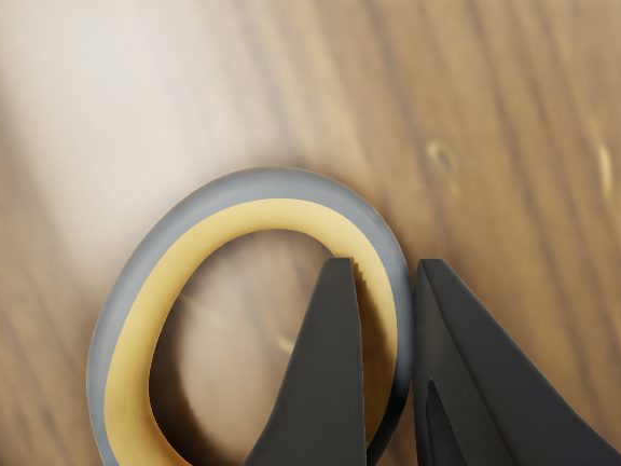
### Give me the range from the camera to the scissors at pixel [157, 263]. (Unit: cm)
8.2 centimeters

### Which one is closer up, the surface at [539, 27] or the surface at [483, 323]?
the surface at [483, 323]

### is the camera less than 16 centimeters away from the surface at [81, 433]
yep

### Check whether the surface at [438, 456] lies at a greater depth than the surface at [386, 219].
nope

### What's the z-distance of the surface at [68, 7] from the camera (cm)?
9.4 centimeters

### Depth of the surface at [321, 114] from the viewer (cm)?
9.7 centimeters

